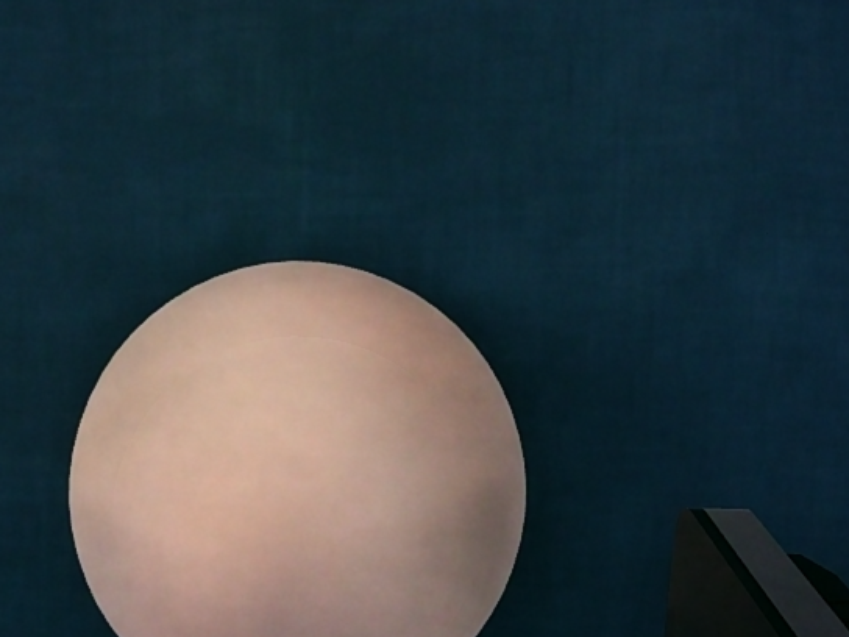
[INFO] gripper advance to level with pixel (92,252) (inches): 2.4
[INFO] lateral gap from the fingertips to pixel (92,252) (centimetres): left 3.2
